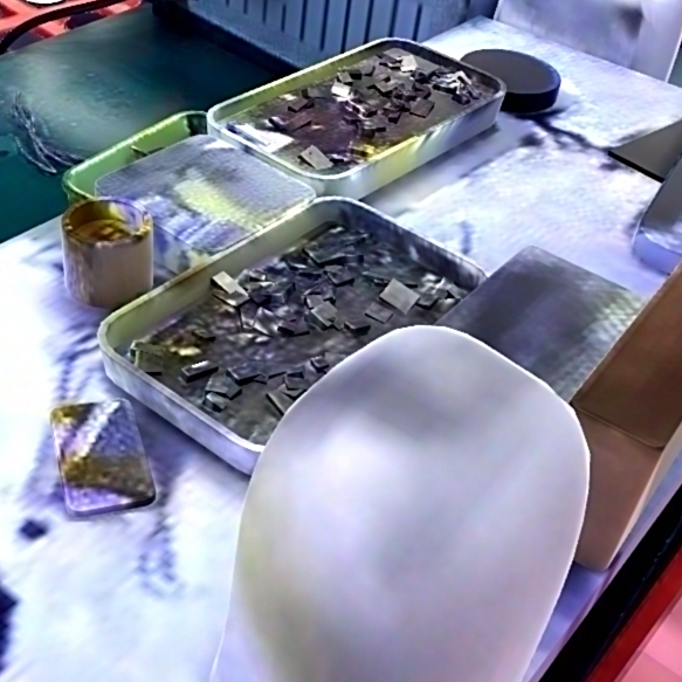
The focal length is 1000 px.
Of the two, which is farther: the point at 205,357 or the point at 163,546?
the point at 205,357

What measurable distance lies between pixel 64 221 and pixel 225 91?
0.302 metres

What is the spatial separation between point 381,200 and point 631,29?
175 mm

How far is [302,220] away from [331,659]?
0.176 metres

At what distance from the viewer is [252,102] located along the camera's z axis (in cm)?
34.7

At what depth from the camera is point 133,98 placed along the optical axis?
0.529 m

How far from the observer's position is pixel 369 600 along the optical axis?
137 mm

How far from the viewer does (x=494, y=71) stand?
40.2 centimetres

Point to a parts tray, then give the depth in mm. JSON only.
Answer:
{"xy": [166, 294], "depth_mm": 262}

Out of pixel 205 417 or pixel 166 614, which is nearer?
pixel 166 614

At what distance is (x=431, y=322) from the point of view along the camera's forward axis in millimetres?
275

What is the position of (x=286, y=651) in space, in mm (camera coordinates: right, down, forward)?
(-8, 48, 151)

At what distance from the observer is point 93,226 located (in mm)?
274

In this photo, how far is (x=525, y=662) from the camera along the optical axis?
0.178m

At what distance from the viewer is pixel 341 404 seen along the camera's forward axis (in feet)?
0.485

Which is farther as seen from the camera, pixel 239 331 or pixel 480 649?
pixel 239 331

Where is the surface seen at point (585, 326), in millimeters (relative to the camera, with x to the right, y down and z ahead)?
(62, -3, 255)

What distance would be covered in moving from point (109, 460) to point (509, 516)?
115 mm

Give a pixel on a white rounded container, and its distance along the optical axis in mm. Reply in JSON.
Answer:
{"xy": [387, 615], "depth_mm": 137}
